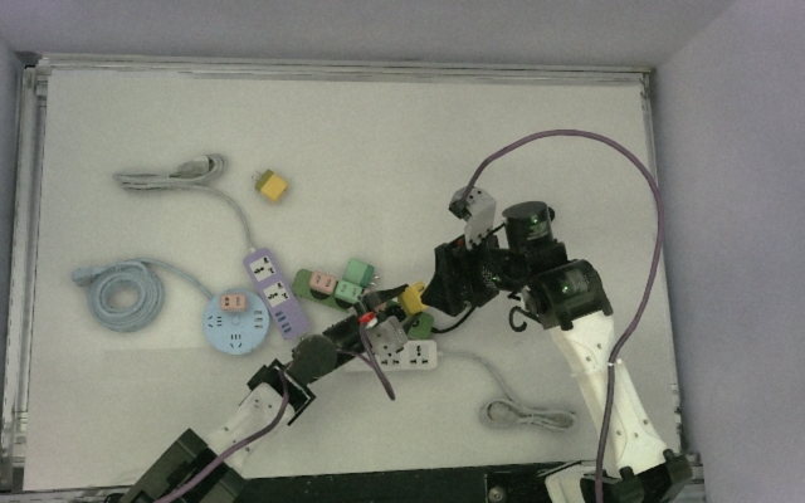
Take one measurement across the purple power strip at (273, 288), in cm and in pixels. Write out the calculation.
Actual size: about 17.4 cm
Edge pixels: (251, 247), (299, 335)
Size in the image = sqrt((299 - 251)^2 + (335 - 247)^2) = 100 px
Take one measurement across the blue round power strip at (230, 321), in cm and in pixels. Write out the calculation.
Actual size: about 11.0 cm
Edge pixels: (202, 321), (270, 321)
Size in the image = 270 - 202 = 68 px
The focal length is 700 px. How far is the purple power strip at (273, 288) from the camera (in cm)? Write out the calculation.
Distance from the camera = focal length * actual size / size in the image = 700 * 17.4 / 100 = 121.8 cm
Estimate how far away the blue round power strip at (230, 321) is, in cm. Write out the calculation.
Distance from the camera = focal length * actual size / size in the image = 700 * 11.0 / 68 = 113.2 cm
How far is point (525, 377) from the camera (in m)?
1.241
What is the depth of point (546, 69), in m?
1.409
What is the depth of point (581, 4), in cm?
115.0
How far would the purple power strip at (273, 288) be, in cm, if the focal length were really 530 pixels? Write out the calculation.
Distance from the camera = focal length * actual size / size in the image = 530 * 17.4 / 100 = 92.2 cm
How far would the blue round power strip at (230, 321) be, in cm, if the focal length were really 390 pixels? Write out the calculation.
Distance from the camera = focal length * actual size / size in the image = 390 * 11.0 / 68 = 63.1 cm
